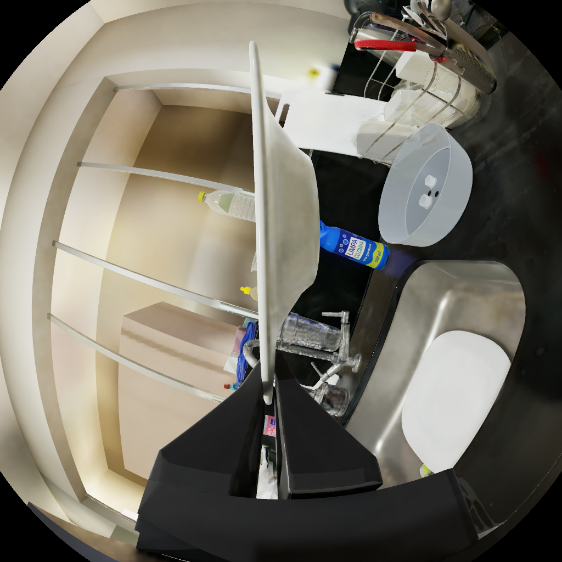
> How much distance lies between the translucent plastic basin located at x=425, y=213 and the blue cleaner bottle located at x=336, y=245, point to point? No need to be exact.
approx 22cm
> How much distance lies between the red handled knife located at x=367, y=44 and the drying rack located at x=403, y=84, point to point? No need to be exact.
approx 42cm
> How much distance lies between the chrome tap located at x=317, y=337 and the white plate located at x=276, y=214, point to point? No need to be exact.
approx 43cm
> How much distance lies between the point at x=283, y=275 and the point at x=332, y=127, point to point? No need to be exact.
approx 67cm
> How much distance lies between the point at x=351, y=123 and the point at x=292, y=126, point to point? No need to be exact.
approx 18cm
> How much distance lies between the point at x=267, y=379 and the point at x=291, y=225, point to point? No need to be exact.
approx 7cm
